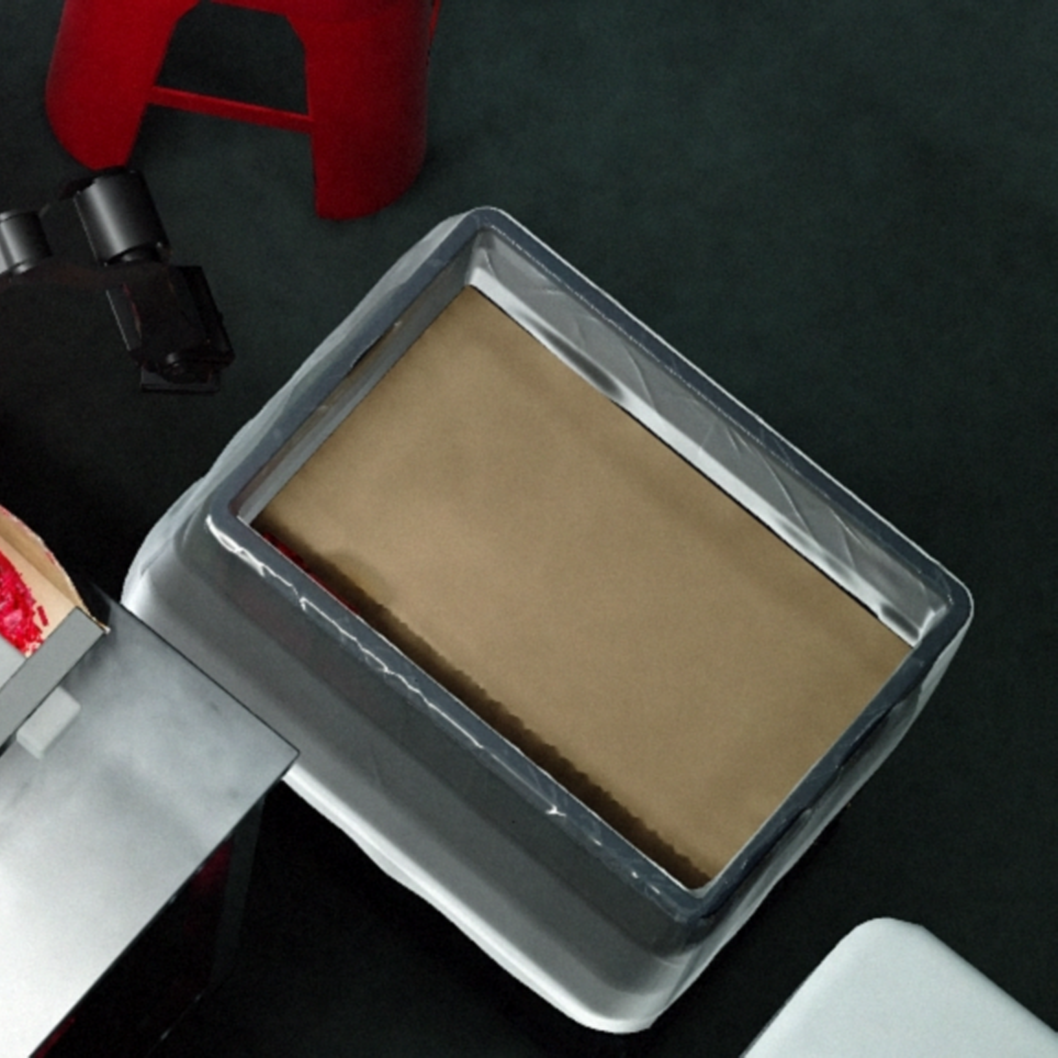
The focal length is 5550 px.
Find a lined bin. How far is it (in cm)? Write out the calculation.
Location: (517, 899)
Endpoints: (281, 389), (809, 844)
Size in pixels = sqrt((809 - 281)**2 + (844 - 389)**2) = 697 px
Real size ~ 57.8 cm
Depth = focal length * real size / size in pixels = 5550 * 57.8 / 697 = 460.2 cm
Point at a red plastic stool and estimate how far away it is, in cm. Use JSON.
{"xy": [390, 122], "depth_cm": 531.7}
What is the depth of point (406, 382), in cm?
476.7
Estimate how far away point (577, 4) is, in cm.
555.4
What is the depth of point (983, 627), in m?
5.372
